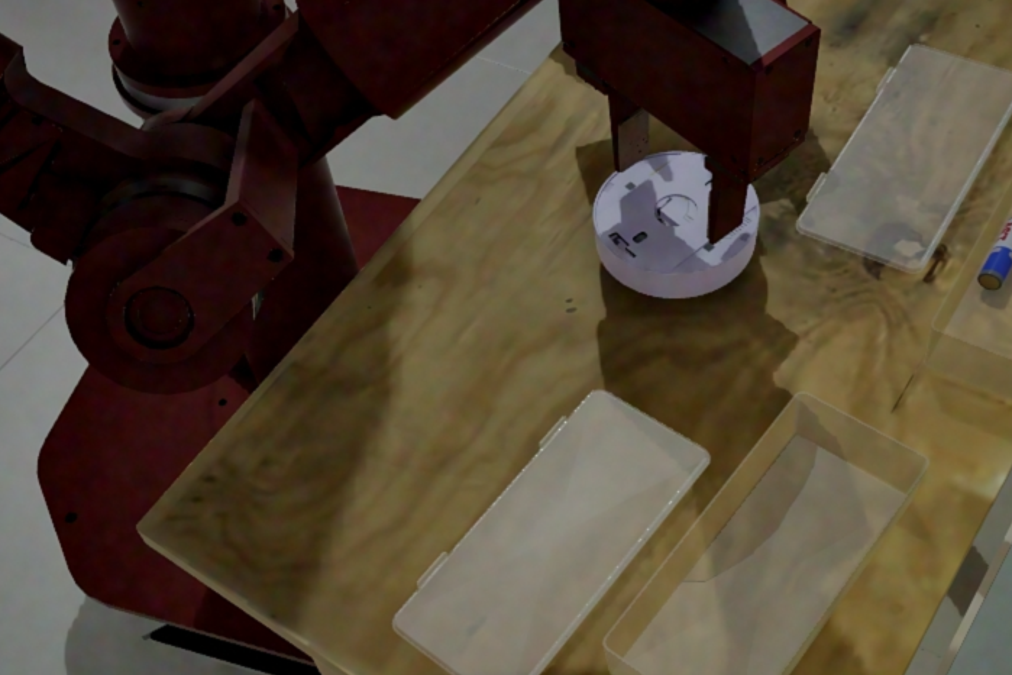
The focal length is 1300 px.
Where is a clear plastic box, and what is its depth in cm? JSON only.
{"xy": [810, 536], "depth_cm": 67.7}
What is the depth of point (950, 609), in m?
1.372
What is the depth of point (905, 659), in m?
0.636
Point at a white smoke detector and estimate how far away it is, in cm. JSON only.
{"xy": [714, 260], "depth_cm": 74.3}
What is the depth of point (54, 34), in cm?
213.0
